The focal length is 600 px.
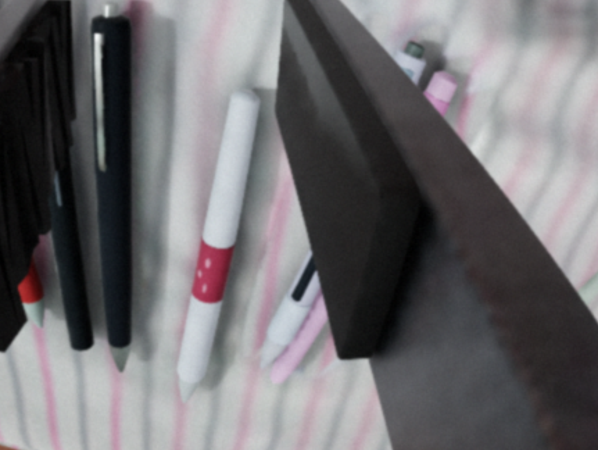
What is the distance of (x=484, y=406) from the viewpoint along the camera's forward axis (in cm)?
3.4

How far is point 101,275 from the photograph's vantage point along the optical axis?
7.93 inches

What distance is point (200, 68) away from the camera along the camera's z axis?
17.8cm

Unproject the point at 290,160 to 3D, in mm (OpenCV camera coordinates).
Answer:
(-1, -8, 78)

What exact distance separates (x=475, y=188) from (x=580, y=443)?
21 mm

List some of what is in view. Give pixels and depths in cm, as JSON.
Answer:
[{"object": "black pen", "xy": [118, 88], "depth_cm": 16.4}, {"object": "white pen", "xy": [193, 367], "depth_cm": 22.8}]

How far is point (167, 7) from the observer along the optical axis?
0.543 ft

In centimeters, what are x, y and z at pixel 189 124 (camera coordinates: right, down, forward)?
(-3.5, -3.2, 18.7)

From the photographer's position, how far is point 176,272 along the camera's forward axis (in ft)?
0.712

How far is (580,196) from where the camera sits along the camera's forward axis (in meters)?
0.231

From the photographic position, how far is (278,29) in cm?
17.6

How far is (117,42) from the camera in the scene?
156 millimetres
